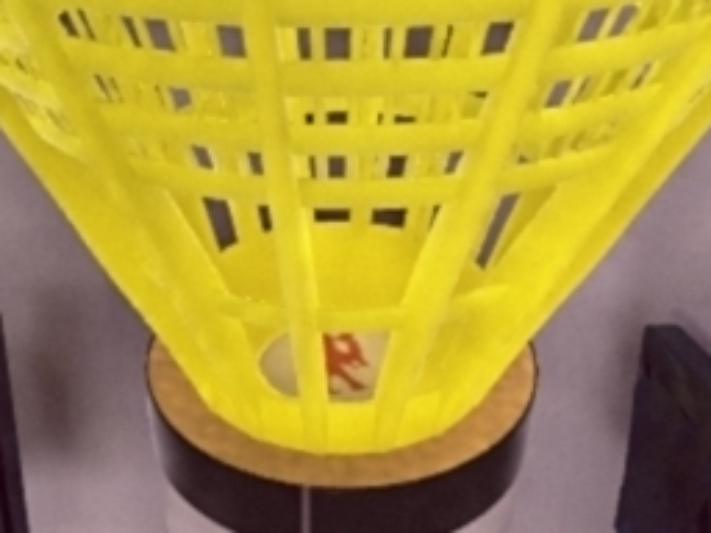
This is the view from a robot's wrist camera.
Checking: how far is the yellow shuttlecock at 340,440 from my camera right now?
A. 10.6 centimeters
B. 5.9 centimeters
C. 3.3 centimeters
B
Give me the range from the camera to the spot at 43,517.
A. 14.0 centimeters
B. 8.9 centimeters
B
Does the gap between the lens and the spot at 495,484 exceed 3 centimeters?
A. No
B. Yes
B
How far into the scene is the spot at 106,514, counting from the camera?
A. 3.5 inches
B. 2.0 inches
A
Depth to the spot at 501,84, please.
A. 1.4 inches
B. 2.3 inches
A
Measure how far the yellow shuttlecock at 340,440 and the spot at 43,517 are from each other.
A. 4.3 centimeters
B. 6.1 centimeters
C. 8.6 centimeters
A
